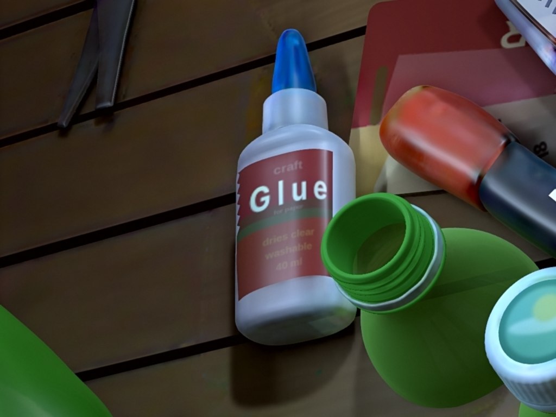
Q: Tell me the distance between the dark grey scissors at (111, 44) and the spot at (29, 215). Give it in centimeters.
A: approximately 6.7 centimetres
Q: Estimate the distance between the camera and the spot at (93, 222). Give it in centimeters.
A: approximately 57.3 centimetres
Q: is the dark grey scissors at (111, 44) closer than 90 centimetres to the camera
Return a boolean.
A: true
